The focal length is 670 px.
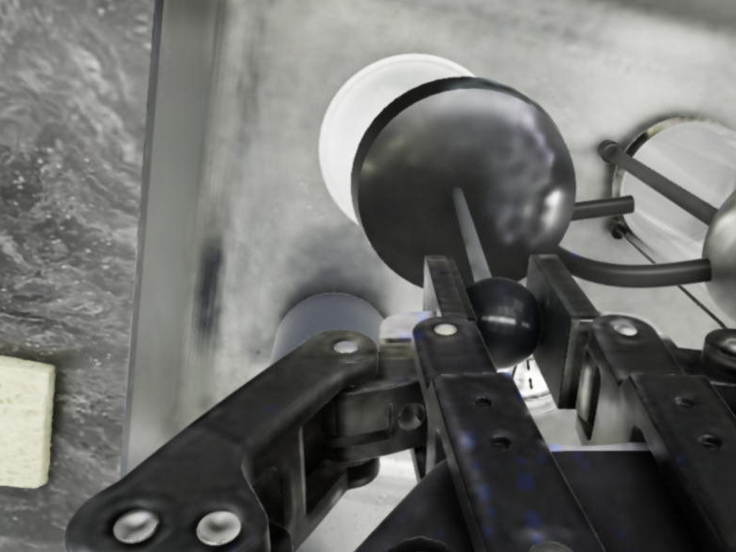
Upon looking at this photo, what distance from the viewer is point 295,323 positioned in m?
0.468

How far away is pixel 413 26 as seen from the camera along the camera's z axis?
434mm

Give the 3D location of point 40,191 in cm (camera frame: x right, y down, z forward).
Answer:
(-15.4, -4.0, 32.5)

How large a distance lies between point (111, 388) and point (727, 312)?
31.8 centimetres

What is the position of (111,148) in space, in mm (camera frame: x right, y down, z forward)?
(-118, -59, 318)

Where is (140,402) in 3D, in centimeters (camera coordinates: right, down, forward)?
(-13.5, 7.5, 41.1)

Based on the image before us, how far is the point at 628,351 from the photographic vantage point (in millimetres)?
115

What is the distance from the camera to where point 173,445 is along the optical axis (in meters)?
0.086

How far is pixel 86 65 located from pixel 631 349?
27.5 centimetres

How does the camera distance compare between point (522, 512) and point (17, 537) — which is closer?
point (522, 512)

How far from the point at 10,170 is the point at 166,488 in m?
0.290

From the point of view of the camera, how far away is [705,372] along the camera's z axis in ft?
0.385

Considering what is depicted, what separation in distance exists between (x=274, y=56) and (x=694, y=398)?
0.396m

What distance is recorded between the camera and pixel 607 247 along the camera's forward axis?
49.3cm

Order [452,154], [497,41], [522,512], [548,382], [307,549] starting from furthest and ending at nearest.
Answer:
[307,549]
[497,41]
[452,154]
[548,382]
[522,512]

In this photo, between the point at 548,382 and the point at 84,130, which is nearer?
the point at 548,382

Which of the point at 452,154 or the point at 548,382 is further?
the point at 452,154

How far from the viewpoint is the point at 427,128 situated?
26.3 centimetres

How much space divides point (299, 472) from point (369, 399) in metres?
0.017

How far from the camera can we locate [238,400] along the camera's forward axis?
9.6cm

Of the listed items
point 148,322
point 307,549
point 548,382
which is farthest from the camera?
point 307,549

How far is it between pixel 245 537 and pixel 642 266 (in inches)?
11.65

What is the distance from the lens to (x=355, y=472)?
0.378 ft
